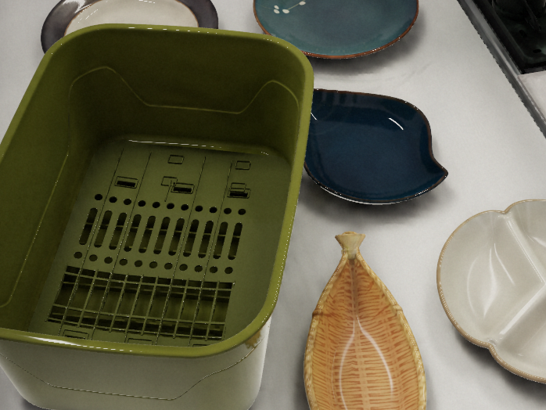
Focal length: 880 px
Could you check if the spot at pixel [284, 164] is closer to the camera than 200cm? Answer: Yep.
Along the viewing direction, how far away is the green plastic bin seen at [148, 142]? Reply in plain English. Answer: Looks like 102.4cm.
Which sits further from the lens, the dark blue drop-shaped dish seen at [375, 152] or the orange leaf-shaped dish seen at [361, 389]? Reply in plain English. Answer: My answer is the dark blue drop-shaped dish.
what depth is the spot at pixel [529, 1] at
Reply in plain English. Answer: 111.0cm.
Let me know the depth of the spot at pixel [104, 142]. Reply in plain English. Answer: Roughly 102.0cm from the viewpoint.
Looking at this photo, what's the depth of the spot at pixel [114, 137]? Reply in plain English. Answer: Close to 102.4cm.
